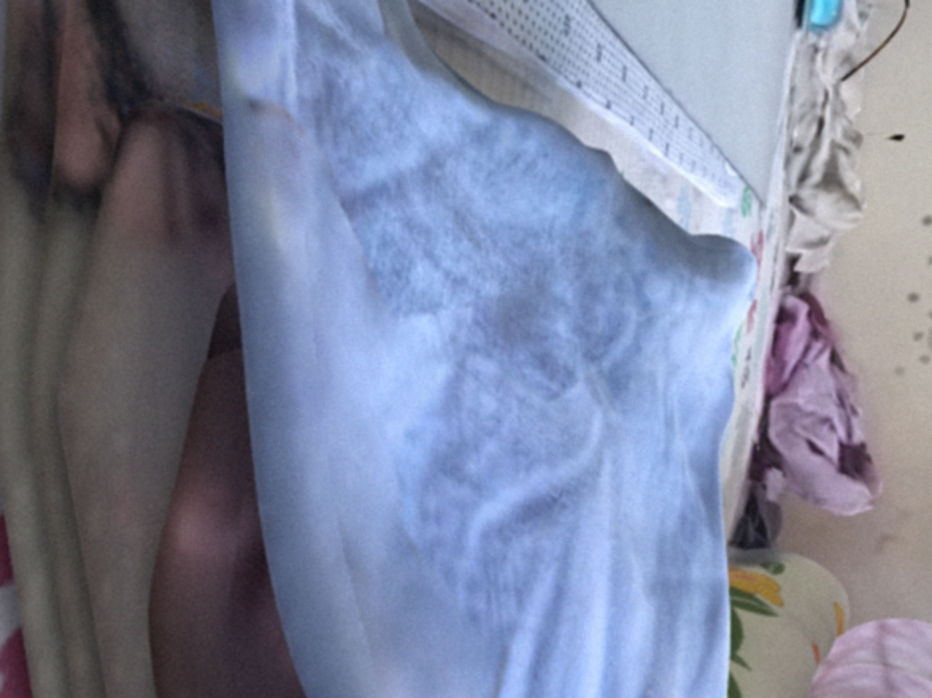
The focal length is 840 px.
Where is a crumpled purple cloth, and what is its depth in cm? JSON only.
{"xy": [810, 435], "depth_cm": 166.8}
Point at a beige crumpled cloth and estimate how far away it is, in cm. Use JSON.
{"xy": [824, 100], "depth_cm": 145.9}
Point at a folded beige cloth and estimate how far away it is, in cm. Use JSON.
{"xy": [143, 421], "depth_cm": 15.9}
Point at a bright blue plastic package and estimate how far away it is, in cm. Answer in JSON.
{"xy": [834, 7], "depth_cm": 138.0}
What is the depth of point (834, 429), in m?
1.72
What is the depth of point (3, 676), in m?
0.18
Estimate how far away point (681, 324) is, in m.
0.32
